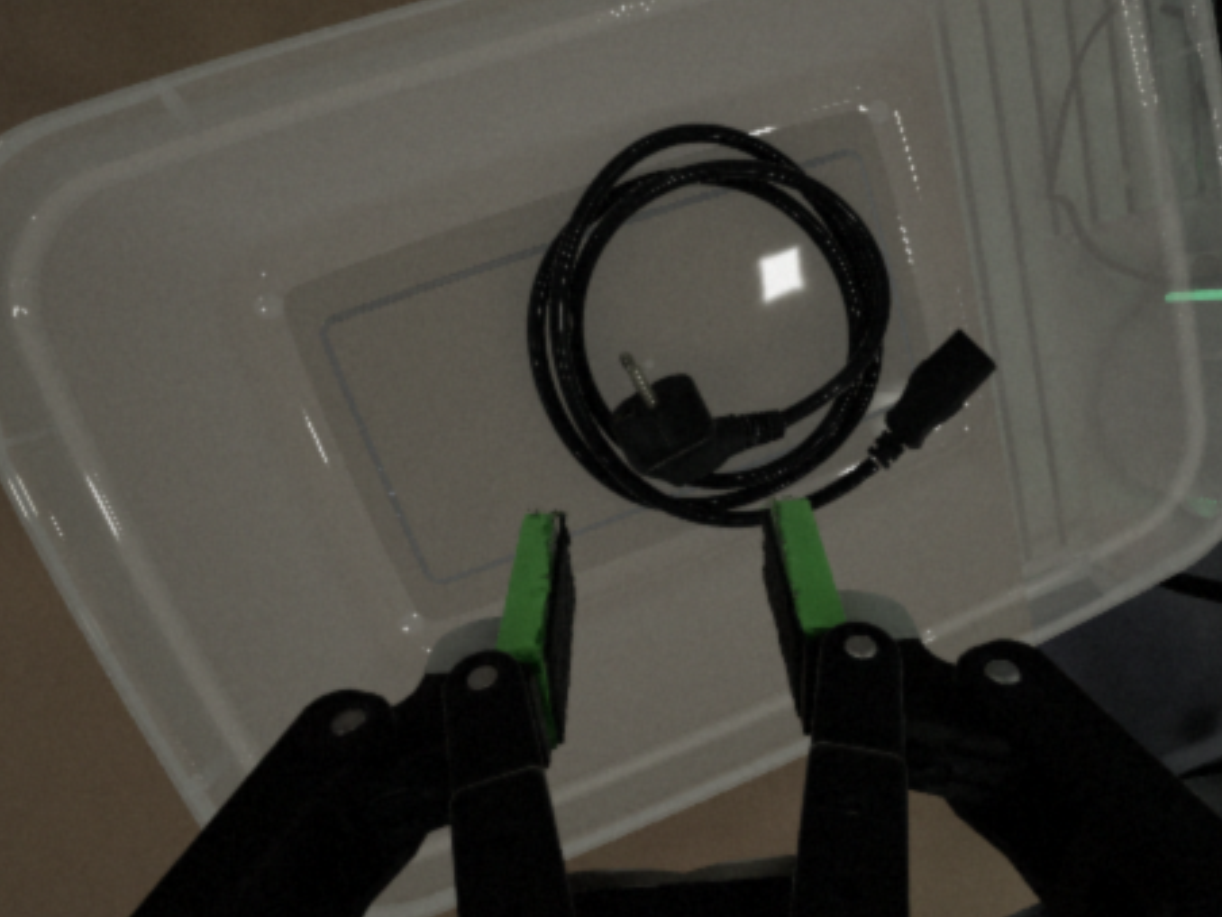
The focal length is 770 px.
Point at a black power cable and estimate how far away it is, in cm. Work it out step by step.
Location: (669, 447)
Opposite edges: (593, 478), (816, 181)
Size in pixels = sqrt((816 - 593)**2 + (478 - 181)**2) = 371 px
Actual size ~ 14.8 cm
Distance from the camera = focal length * actual size / size in pixels = 770 * 14.8 / 371 = 30.7 cm
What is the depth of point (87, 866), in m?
0.301
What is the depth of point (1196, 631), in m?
1.584
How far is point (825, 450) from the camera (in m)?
0.326
